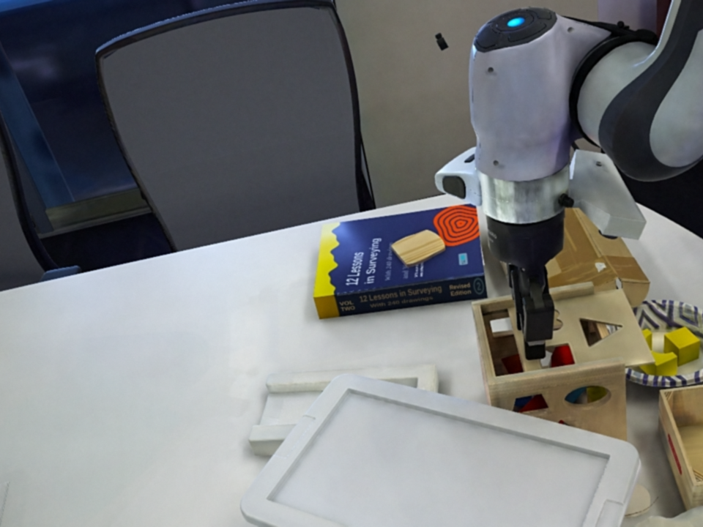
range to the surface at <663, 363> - 986 mm
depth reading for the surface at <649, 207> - 2603 mm
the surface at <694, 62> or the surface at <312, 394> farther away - the surface at <312, 394>
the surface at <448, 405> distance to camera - 874 mm
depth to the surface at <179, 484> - 1027 mm
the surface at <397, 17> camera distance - 2541 mm
